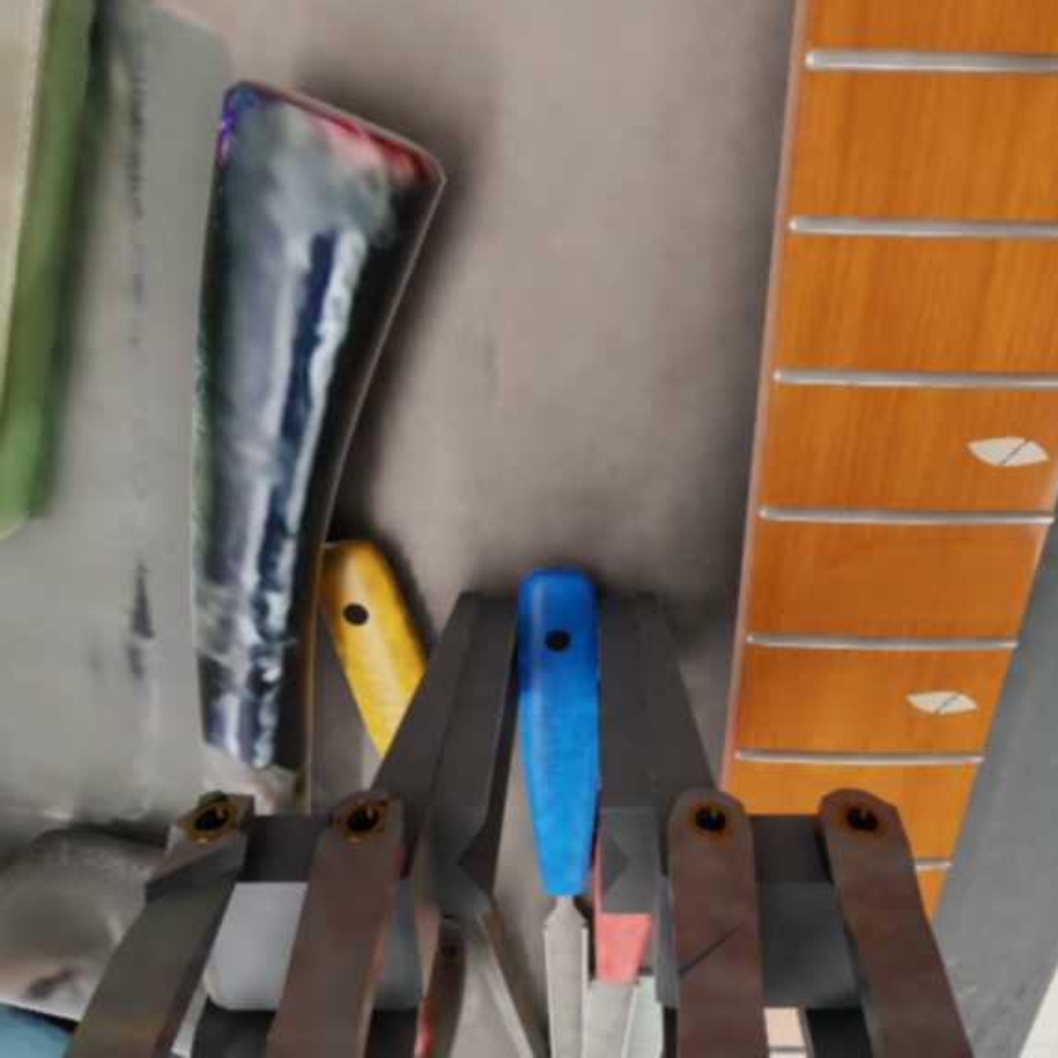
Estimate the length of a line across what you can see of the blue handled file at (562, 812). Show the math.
Actual span ≈ 1.5 cm
Edge pixels: (531, 812), (595, 812)
Apparent span = 595 − 531 = 64 px
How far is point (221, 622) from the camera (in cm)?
13.1
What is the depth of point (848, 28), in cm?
9.6
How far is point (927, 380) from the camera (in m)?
0.112
